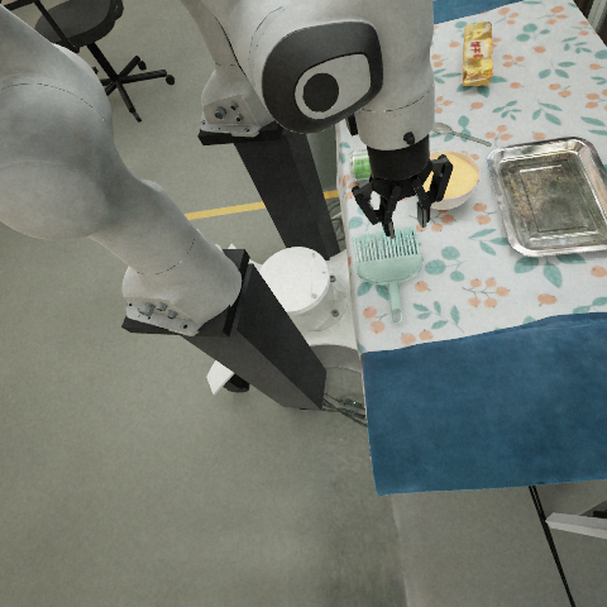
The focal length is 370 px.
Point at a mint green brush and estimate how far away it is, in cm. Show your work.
Position in the image: (390, 275)
Opposite edges: (363, 280), (418, 272)
Span in pixels = sqrt((418 - 363)^2 + (280 - 272)^2) = 56 px
Real span: about 9.4 cm
Depth = focal length * real span / span in pixels = 370 * 9.4 / 56 = 62.1 cm
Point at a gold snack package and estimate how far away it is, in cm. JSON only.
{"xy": [481, 51], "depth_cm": 80.9}
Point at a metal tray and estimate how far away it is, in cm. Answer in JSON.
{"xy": [557, 182], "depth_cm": 67.0}
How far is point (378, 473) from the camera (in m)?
0.512
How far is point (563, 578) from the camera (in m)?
0.959
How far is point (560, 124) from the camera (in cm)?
73.4
